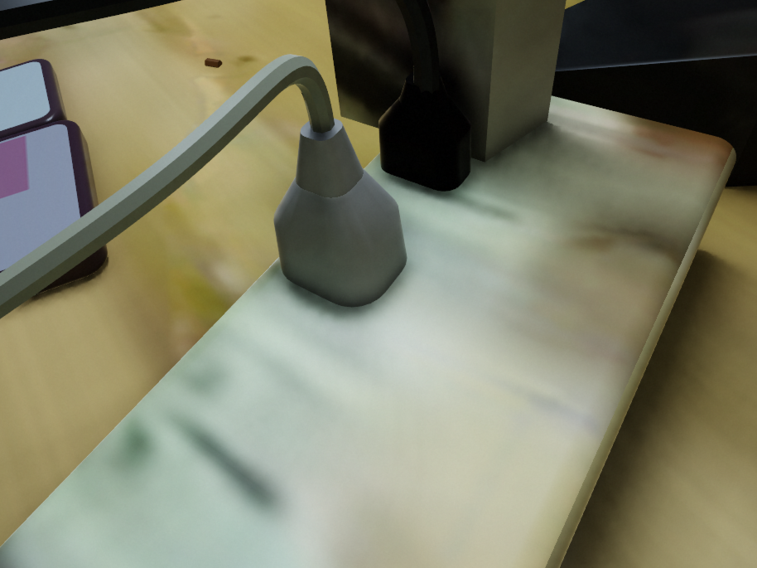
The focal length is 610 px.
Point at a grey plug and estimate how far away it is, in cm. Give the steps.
Location: (313, 220)
Endpoints: (274, 223), (396, 203)
Span in pixels = √((396 − 274)² + (223 − 203)²) = 124 px
Actual span ≈ 2.5 cm
Depth = focal length × actual span ÷ span in pixels = 610 × 2.5 ÷ 124 = 12.3 cm
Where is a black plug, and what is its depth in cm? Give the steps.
Location: (407, 147)
Endpoints: (379, 131), (471, 131)
Span in pixels = 471 − 379 = 92 px
Actual span ≈ 2.1 cm
Depth = focal length × actual span ÷ span in pixels = 610 × 2.1 ÷ 92 = 13.9 cm
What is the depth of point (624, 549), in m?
0.12
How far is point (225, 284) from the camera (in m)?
0.18
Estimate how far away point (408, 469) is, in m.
0.10
